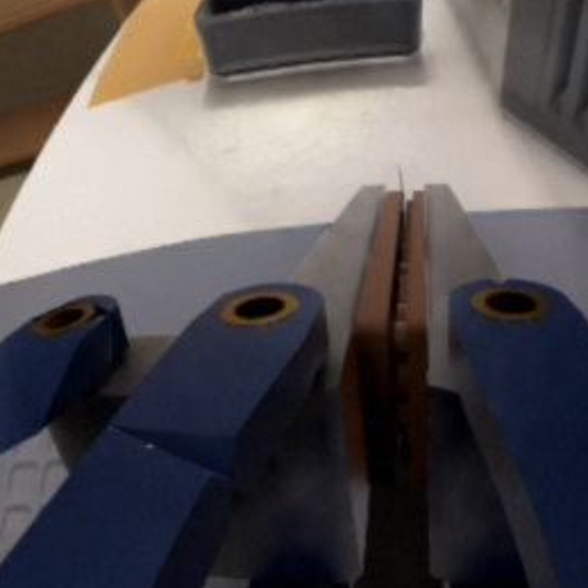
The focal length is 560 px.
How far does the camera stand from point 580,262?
0.358 ft

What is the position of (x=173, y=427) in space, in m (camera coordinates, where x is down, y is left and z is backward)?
(0.007, 0.007, -0.030)

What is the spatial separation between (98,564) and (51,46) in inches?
79.41

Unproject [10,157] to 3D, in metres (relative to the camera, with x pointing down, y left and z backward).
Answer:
(-0.444, 0.897, -1.607)

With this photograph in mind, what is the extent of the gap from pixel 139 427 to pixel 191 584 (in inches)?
0.40

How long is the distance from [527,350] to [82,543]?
28mm

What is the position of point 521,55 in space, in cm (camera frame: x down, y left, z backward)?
(-6.6, -5.7, -13.4)

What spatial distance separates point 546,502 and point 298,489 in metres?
0.026

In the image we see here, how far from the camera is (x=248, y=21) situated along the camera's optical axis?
0.559 feet

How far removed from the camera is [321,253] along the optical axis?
2.66 inches

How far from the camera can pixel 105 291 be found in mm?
131

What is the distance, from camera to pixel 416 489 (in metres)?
0.088

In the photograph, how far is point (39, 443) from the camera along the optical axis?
11.0 cm

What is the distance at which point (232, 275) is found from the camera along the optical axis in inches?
4.86

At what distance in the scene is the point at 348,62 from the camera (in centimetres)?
18.2

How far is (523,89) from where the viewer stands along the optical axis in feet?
0.461
